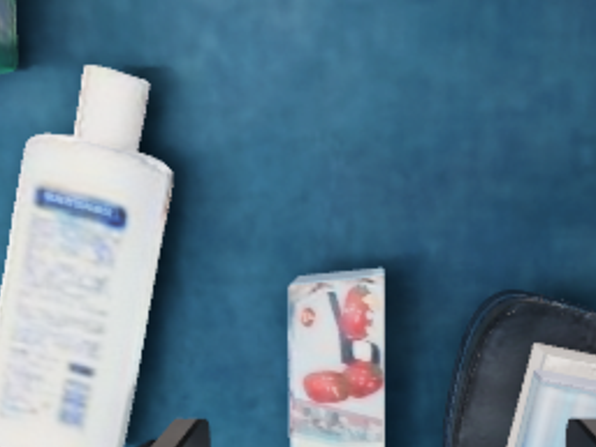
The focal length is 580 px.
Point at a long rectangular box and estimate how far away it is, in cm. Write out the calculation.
Position in the image: (328, 424)
Edge pixels: (289, 418), (384, 418)
Apparent span = 384 - 289 = 95 px
Physical span: about 4.9 cm
Distance = focal length * physical span / apparent span = 580 * 4.9 / 95 = 29.9 cm
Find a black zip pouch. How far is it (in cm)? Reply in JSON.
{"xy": [471, 436], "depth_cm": 30.2}
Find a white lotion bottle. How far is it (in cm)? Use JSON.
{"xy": [77, 193], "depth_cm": 29.1}
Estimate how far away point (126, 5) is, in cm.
31.0
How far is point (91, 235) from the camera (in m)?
0.294
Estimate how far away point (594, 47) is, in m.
0.310
